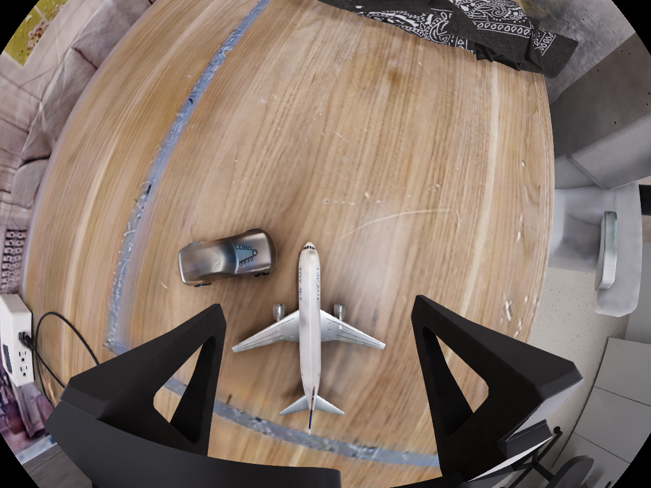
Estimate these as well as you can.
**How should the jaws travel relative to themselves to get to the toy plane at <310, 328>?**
0.007 metres left / 0.070 metres down / 0.056 metres forward

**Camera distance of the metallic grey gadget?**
roughly 0.201 metres

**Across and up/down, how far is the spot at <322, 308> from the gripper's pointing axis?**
0.003 metres right / 0.074 metres down

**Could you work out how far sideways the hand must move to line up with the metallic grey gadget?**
0.076 metres left

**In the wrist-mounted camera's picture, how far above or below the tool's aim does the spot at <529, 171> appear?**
0.045 metres up

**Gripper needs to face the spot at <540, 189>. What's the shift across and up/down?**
0.275 metres right / 0.027 metres up

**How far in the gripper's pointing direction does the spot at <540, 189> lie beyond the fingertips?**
roughly 0.149 metres

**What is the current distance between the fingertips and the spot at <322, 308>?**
roughly 0.112 metres

